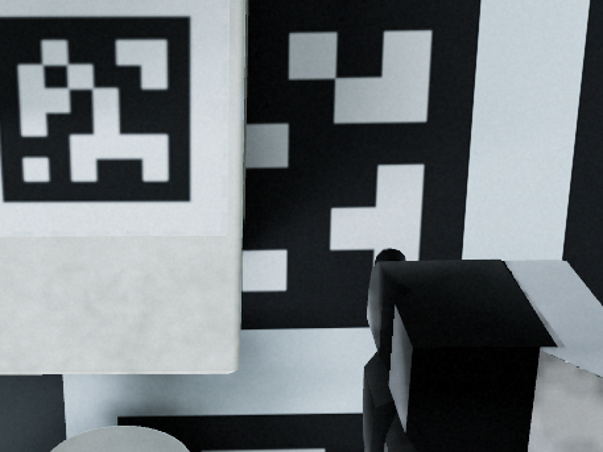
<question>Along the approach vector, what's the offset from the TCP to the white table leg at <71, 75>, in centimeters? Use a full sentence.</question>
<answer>The forward distance from the fingertips along the gripper's axis to the white table leg at <71, 75> is 2.6 cm.</answer>
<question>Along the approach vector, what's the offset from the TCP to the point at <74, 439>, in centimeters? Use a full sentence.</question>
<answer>The forward distance from the fingertips along the gripper's axis to the point at <74, 439> is 4.8 cm.</answer>
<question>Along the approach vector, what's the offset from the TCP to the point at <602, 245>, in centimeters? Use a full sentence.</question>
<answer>The forward distance from the fingertips along the gripper's axis to the point at <602, 245> is 5.6 cm.</answer>
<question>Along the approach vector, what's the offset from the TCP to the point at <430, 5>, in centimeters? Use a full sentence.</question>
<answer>The forward distance from the fingertips along the gripper's axis to the point at <430, 5> is 5.6 cm.</answer>
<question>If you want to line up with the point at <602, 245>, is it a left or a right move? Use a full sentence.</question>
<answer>For alignment with the point at <602, 245>, the direction of travel is right.</answer>
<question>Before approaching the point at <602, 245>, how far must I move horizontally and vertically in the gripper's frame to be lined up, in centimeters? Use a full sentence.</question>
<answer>To line the gripper up with the point at <602, 245> in its own frame, it should move 6.5 cm right and 1.5 cm down.</answer>
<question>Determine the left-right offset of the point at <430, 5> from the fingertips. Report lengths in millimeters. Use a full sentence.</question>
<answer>The left-right offset of the point at <430, 5> with respect to the end effector is 40 mm right.</answer>
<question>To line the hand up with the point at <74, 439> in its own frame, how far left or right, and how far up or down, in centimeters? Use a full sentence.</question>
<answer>To center the point at <74, 439> on the tool axis, the gripper moves 0.5 cm left and 4.0 cm down.</answer>
